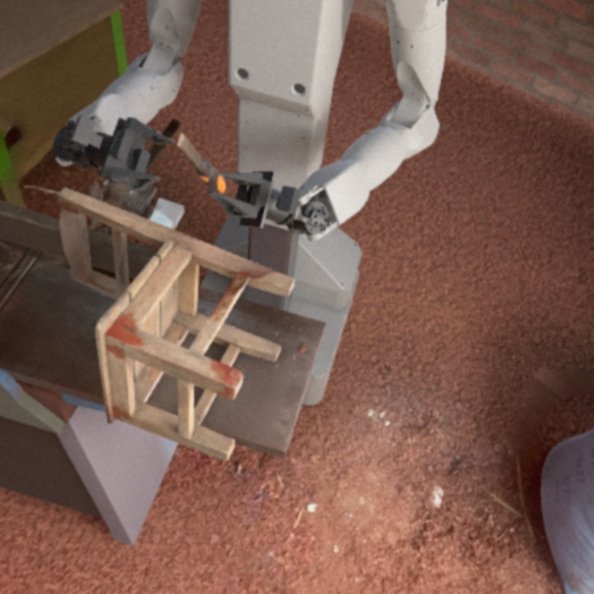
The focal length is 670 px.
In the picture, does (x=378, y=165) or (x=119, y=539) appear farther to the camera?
(x=119, y=539)

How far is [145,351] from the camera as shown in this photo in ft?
3.73

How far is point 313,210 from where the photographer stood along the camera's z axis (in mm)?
1243

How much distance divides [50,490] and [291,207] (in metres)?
1.22

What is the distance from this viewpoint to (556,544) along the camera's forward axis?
2.01 metres

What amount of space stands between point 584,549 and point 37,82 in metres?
2.28

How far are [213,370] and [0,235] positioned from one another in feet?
2.51

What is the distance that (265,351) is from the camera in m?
1.46

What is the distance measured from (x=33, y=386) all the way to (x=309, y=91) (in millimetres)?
843

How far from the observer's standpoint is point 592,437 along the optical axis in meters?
1.91

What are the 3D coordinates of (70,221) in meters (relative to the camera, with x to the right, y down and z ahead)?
(-0.456, -0.154, 1.380)

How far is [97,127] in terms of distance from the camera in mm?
1204

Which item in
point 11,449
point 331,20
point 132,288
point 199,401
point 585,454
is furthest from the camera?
point 585,454

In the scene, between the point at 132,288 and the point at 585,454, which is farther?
the point at 585,454

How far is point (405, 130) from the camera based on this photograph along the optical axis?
1.45 m

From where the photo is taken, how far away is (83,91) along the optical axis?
255.7 centimetres

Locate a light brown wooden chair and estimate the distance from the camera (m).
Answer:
(131, 357), 1.162 m

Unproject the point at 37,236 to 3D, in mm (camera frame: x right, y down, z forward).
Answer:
(-586, -137, 1553)
